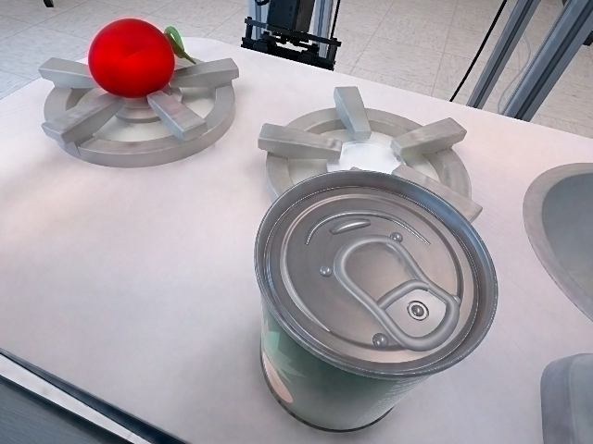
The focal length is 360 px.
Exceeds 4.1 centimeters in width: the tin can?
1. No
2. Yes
2
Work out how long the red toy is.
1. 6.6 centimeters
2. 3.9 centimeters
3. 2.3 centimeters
1
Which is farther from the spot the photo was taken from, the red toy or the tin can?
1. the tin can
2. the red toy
2
